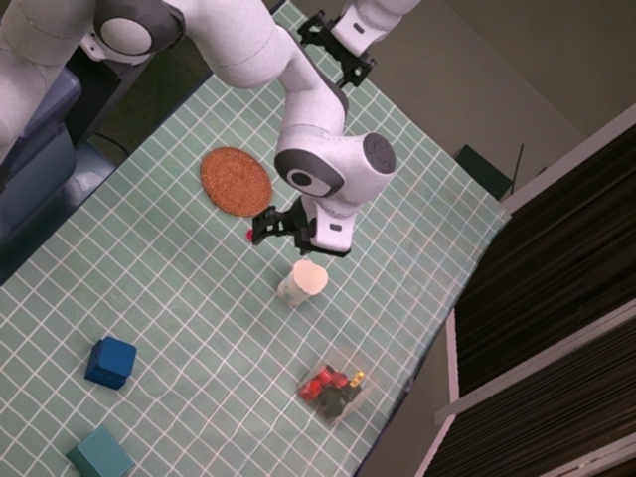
Nearer to camera: the white paper cup at x=308, y=276, or the blue box at x=101, y=365?
A) the blue box
B) the white paper cup
A
The spot at x=30, y=377 is how far from the camera?
A) 129 cm
B) 212 cm
B
From the camera's viewpoint, is the spot at x=410, y=356 closer in than the spot at x=78, y=440?
A) No
B) Yes
A
What's the distance from my viewpoint to the clear box at x=332, y=395?
A) 231 cm
B) 118 cm
C) 60 cm
A
What's the straight distance from the clear box at x=332, y=395 over to the white paper cup at x=308, y=276?
A) 26 cm
B) 17 cm
C) 11 cm
A
